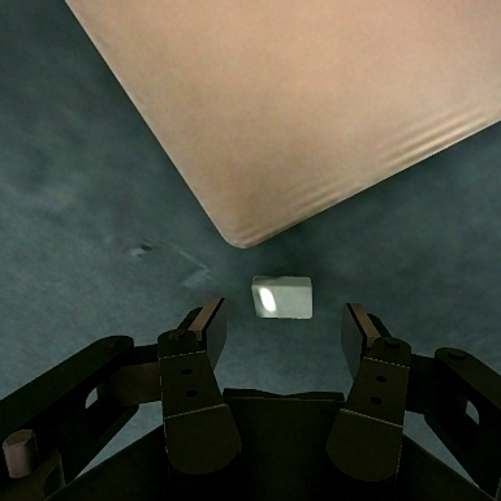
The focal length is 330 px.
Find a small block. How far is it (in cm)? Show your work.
Position in the image: (273, 305)
Endpoints: (254, 297), (311, 297)
Apparent size = 311 - 254 = 57 px
Real size ≈ 2.8 cm
Depth = focal length · real size / apparent size = 330 · 2.8 / 57 = 16.2 cm
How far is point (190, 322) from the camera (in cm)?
13.2
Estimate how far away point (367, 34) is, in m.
0.105
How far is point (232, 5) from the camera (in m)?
0.101
